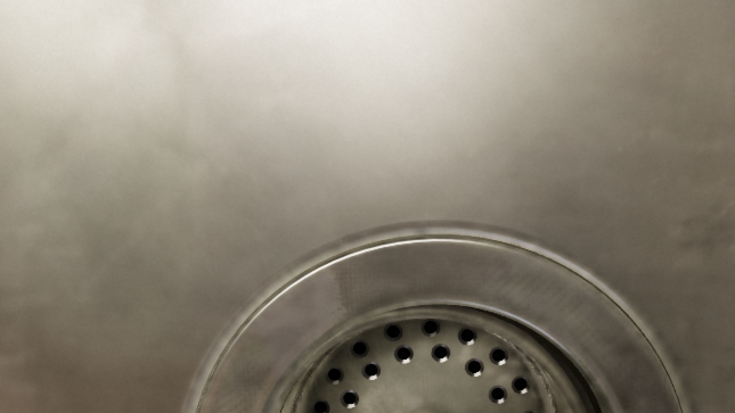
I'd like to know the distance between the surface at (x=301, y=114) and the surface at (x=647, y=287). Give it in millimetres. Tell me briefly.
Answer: Around 85 millimeters, point to point.
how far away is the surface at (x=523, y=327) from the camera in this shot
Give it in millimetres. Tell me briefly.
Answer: Maybe 152 millimeters.
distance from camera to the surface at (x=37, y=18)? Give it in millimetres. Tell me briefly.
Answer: 147 millimeters, roughly.
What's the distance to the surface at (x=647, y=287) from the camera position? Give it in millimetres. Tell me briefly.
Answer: Maybe 142 millimeters.
